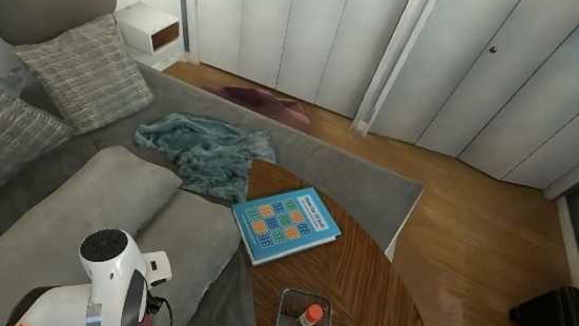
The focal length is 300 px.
Quick question, how long is the blue book at 291,229? (Unit: cm)
=> The overall length of the blue book at 291,229 works out to 23.8 centimeters.
is the blue book at 291,229 thinner than 31 centimeters across
(yes/no)
=> Yes
For this image, determine the depth of the patterned pillow at 98,78. (Unit: cm)
=> From the lens, the patterned pillow at 98,78 is about 142.1 centimeters away.
